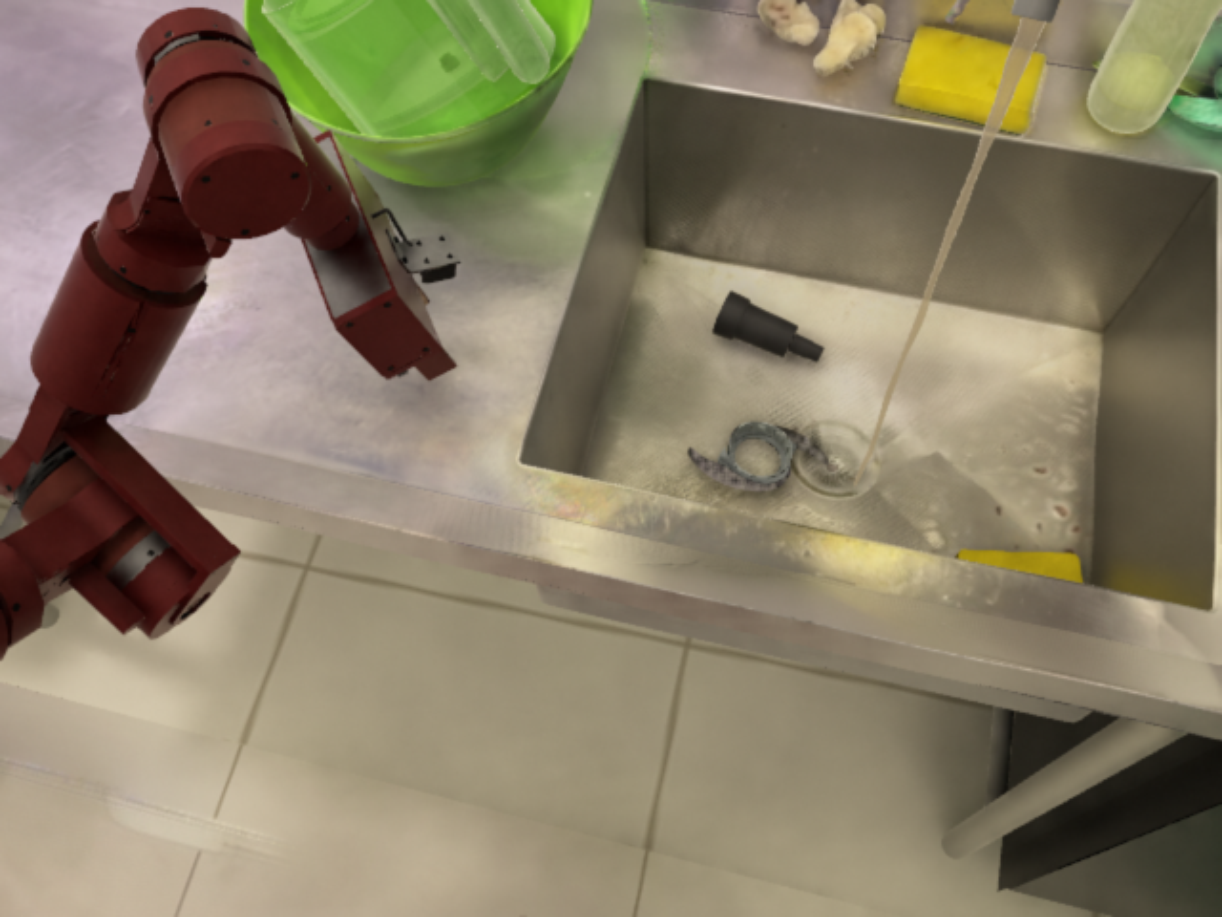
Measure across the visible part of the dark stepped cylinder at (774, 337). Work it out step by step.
Physical size ≈ 11.3 cm
Endpoints: (719, 310), (819, 360)
Size in pixels = √((819 − 719)² + (360 − 310)²) = 112 px
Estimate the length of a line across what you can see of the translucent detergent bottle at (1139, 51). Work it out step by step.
Physical size ≈ 6.6 cm
Endpoints: (1113, 37), (1185, 76)
Size in pixels = √((1185 − 1113)² + (76 − 37)²) = 82 px
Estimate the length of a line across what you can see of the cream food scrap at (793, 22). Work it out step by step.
Physical size ≈ 5.2 cm
Endpoints: (763, 22), (819, 22)
Size in pixels = 819 − 763 = 56 px
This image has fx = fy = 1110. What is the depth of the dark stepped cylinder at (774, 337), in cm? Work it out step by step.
Distance = focal length × physical size ÷ size in pixels = 1110 × 11.3 ÷ 112 = 112.0 cm
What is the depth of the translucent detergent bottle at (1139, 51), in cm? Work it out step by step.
Distance = focal length × physical size ÷ size in pixels = 1110 × 6.6 ÷ 82 = 89.3 cm
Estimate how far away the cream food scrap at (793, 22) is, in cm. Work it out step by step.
Distance = focal length × physical size ÷ size in pixels = 1110 × 5.2 ÷ 56 = 103.1 cm
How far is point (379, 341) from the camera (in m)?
0.68
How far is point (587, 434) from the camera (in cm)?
108.8
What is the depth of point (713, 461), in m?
1.08
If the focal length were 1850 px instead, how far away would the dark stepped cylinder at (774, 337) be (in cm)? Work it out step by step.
Distance = focal length × physical size ÷ size in pixels = 1850 × 11.3 ÷ 112 = 186.7 cm
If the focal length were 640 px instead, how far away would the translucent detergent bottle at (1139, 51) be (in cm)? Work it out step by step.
Distance = focal length × physical size ÷ size in pixels = 640 × 6.6 ÷ 82 = 51.5 cm
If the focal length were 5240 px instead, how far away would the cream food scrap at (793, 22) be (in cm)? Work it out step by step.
Distance = focal length × physical size ÷ size in pixels = 5240 × 5.2 ÷ 56 = 486.6 cm
